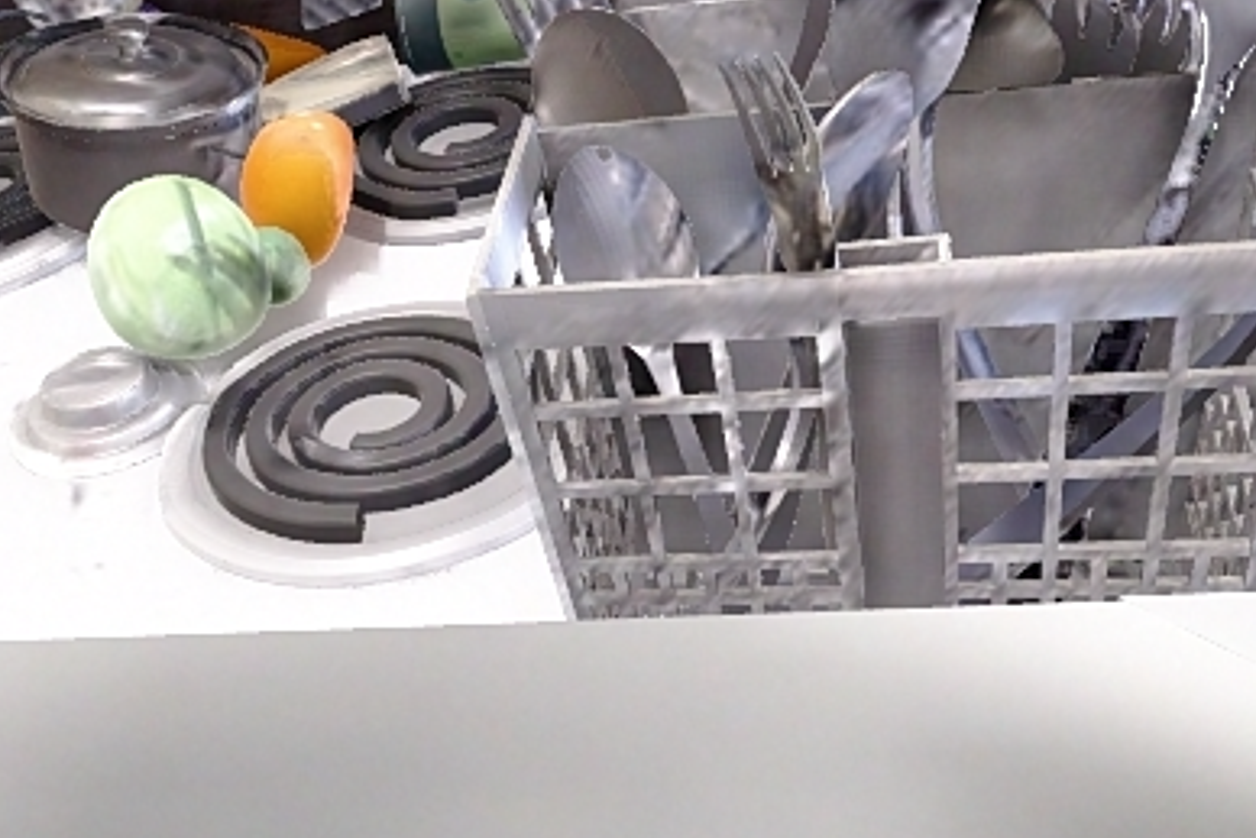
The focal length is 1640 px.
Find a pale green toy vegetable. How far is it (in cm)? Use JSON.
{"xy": [182, 263], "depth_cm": 46.8}
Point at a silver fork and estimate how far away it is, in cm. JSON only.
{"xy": [807, 218], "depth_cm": 25.0}
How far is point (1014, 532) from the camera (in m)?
0.322
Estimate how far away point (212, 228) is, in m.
0.472
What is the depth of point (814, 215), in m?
0.249
